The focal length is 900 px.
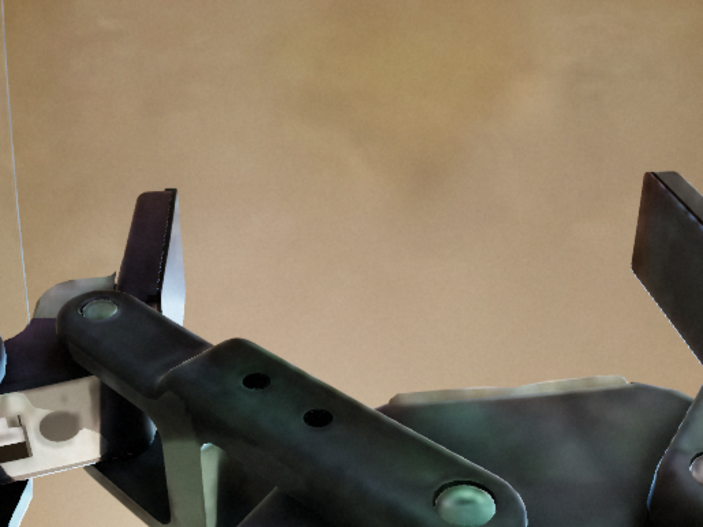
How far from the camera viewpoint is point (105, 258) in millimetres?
403

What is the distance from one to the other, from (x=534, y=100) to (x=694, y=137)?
10.6 cm

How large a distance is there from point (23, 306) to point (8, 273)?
17 millimetres

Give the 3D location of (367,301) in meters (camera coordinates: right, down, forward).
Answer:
(0.008, 0.018, 0.444)

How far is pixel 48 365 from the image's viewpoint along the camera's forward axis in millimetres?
111

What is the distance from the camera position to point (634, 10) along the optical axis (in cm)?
44.4

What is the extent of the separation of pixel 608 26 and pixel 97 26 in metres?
0.26

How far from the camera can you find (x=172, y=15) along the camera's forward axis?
0.38 meters

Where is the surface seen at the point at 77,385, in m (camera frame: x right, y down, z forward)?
(-0.035, 0.016, 0.111)

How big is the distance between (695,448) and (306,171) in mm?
343

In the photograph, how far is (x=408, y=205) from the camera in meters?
0.44

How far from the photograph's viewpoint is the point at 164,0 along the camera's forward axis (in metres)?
0.38

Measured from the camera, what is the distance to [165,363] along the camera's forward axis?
0.10 meters

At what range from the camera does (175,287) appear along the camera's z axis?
143mm

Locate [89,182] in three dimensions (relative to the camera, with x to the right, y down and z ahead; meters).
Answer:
(-0.118, -0.036, 0.391)

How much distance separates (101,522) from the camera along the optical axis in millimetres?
437
